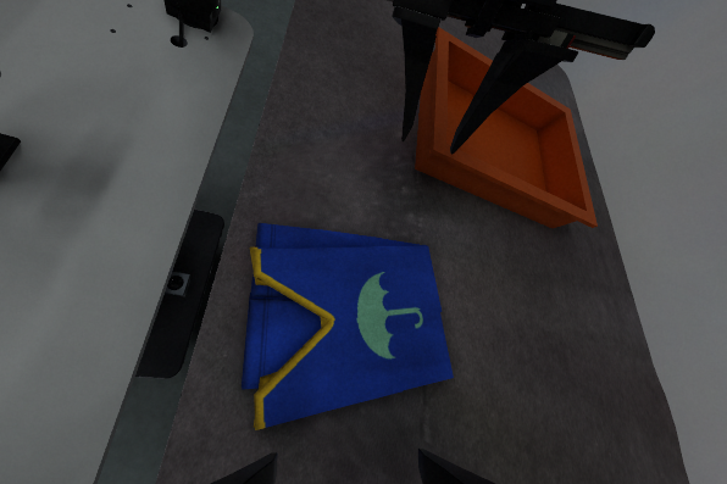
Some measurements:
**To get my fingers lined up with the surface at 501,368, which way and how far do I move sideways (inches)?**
9 inches to the right.

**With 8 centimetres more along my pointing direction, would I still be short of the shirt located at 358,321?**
Yes.

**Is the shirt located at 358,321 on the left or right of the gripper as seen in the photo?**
Right.

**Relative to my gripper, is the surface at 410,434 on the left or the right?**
Right.

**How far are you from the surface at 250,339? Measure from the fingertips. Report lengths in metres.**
About 0.15 metres.

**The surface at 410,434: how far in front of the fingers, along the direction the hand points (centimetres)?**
About 16 centimetres.

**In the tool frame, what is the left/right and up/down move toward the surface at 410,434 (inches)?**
It's 3 inches to the right and 3 inches down.

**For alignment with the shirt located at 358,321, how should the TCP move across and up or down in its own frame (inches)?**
1 inch to the right, 2 inches up.

